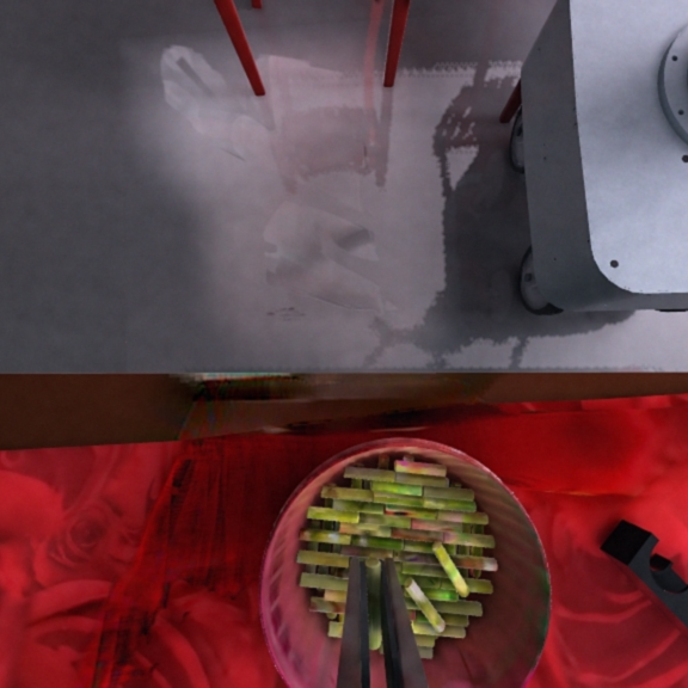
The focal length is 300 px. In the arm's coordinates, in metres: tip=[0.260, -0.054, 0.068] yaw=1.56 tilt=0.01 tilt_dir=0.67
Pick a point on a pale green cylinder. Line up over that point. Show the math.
Pale green cylinder: pixel (425, 609)
Spot straight below the gripper: (367, 521)
Error right in the picture ≈ 0.039 m
Error up in the picture ≈ -0.054 m
Picture right, in the arm's axes = (cos(yaw), sin(yaw)) = (cos(1.56), sin(1.56)) = (0.011, 1.000)
Picture up, in the arm's axes = (-sin(yaw), cos(yaw)) = (-1.000, 0.011)
Move = error right · picture right + error up · picture up = 0.039 · (0.011, 1.000) + (-0.054) · (-1.000, 0.011) = (0.054, 0.038) m
Goal = tip + move = (0.260, -0.054) + (0.054, 0.038) = (0.314, -0.016) m
Distance to move = √(0.054² + 0.038²) = 0.066 m
Lined up before the move (within 0.02 m)? 0.066 ≥ 0.02, so no
